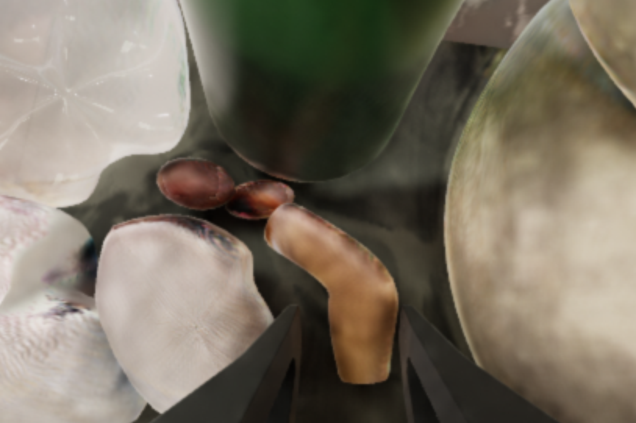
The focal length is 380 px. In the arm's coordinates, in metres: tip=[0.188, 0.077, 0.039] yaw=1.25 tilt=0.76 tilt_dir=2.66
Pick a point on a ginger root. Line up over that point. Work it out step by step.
Ginger root: at (289, 223)
Where the gripper would land: (343, 321)
Error right in the picture ~ -0.019 m
Error up in the picture ~ 0.028 m
Picture right, in the arm's axes = (cos(yaw), sin(yaw)) = (cos(1.25), sin(1.25)) = (0.315, 0.949)
Picture up, in the arm's axes = (-sin(yaw), cos(yaw)) = (-0.949, 0.315)
Move = error right * picture right + error up * picture up = -0.019 * (0.315, 0.949) + 0.028 * (-0.949, 0.315) = (-0.033, -0.009) m
Goal = tip + move = (0.188, 0.077) + (-0.033, -0.009) = (0.155, 0.068) m
Length of the move = sqrt((-0.033)**2 + (-0.009)**2) = 0.034 m
Lined up to begin with (within 0.02 m)? 0.034 >= 0.02, so no
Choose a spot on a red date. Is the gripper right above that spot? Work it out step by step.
Red date: at (183, 177)
Where the gripper would land: (343, 321)
Error right in the picture ~ -0.051 m
Error up in the picture ~ 0.042 m
Picture right, in the arm's axes = (cos(yaw), sin(yaw)) = (cos(1.25), sin(1.25)) = (0.315, 0.949)
Picture up, in the arm's axes = (-sin(yaw), cos(yaw)) = (-0.949, 0.315)
Move = error right * picture right + error up * picture up = -0.051 * (0.315, 0.949) + 0.042 * (-0.949, 0.315) = (-0.056, -0.035) m
Goal = tip + move = (0.188, 0.077) + (-0.056, -0.035) = (0.132, 0.042) m
Length of the move = sqrt((-0.056)**2 + (-0.035)**2) = 0.066 m
Lined up (within 0.02 m)? 0.066 >= 0.02, so no
